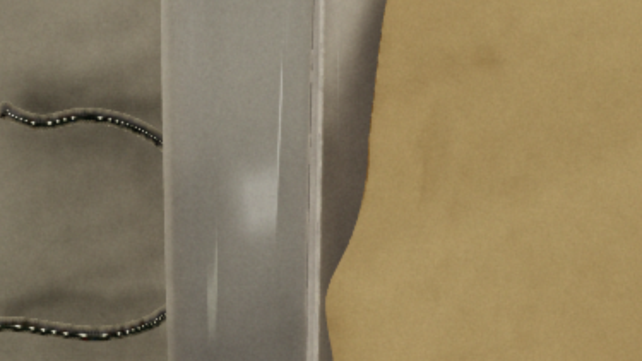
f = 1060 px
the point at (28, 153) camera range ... 218 mm.
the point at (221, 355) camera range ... 123 mm.
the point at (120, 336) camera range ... 211 mm.
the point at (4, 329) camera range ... 210 mm.
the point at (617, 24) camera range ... 230 mm.
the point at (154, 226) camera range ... 229 mm.
